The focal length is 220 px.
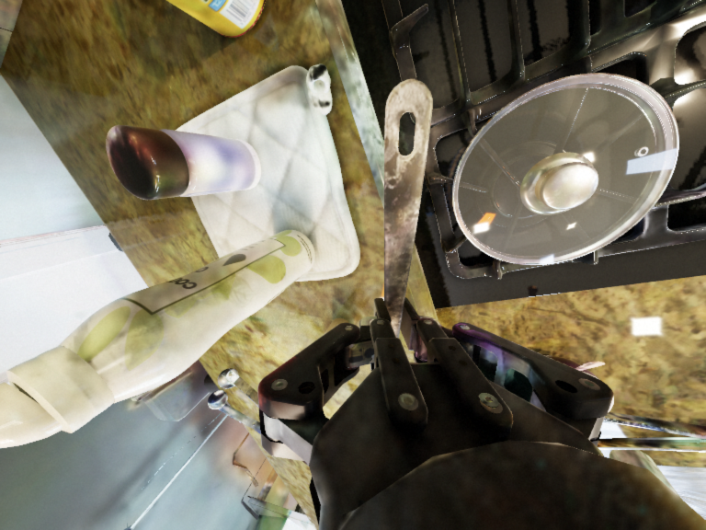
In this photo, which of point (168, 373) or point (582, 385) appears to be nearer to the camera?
point (582, 385)

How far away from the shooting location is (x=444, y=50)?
276 millimetres

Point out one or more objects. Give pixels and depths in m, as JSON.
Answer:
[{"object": "grate", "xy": [609, 12], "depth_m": 0.210}, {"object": "clear glass pot lid", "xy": [559, 171], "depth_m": 0.201}]

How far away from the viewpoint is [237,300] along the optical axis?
14.9cm

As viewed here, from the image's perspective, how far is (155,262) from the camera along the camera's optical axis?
1.217 feet

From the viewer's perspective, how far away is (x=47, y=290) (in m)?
1.013

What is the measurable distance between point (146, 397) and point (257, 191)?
1.881 m

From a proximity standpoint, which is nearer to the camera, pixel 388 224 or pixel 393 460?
pixel 393 460

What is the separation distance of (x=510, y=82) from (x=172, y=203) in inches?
17.52

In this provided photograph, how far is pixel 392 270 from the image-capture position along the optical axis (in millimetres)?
141

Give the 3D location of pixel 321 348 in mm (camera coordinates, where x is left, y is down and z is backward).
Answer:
(15, 38, -100)

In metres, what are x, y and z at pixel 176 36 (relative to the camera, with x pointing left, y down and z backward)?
(0.172, -0.222, -0.212)

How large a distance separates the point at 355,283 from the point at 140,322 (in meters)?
0.183

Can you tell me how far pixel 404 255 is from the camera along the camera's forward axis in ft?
0.443

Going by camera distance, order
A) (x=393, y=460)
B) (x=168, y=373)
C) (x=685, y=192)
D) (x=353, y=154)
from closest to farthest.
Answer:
(x=393, y=460) < (x=168, y=373) < (x=353, y=154) < (x=685, y=192)

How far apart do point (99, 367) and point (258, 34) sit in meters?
0.262

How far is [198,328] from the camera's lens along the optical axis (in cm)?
12.3

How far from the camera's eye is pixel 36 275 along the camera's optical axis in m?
0.995
